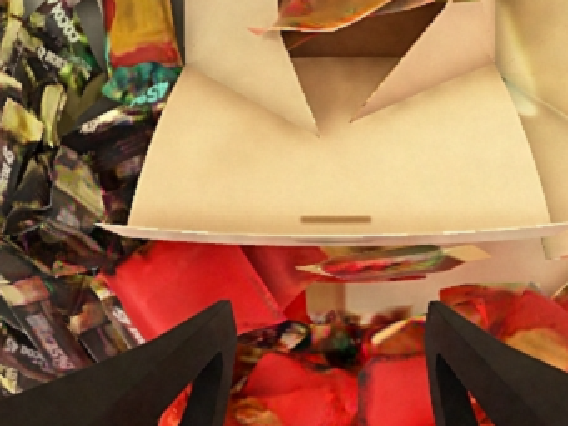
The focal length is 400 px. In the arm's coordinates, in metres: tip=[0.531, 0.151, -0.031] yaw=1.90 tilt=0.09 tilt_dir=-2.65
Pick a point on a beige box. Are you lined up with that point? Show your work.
Beige box: at (392, 173)
Spot straight below the gripper: (333, 267)
Gap right in the picture ≈ 0.018 m
Gap up in the picture ≈ 0.034 m
Picture right, in the arm's axes = (cos(yaw), sin(yaw)) = (cos(1.90), sin(1.90)) = (-0.323, 0.946)
Picture up, in the arm's axes = (-sin(yaw), cos(yaw)) = (-0.946, -0.323)
Move = gap right · picture right + gap up · picture up = 0.018 · (-0.323, 0.946) + 0.034 · (-0.946, -0.323) = (-0.038, 0.006) m
Goal = tip + move = (0.531, 0.151) + (-0.038, 0.006) = (0.493, 0.157) m
Distance to move = √((-0.038)² + 0.006²) = 0.038 m
Lined up (within 0.02 m)? 0.038 ≥ 0.02, so no
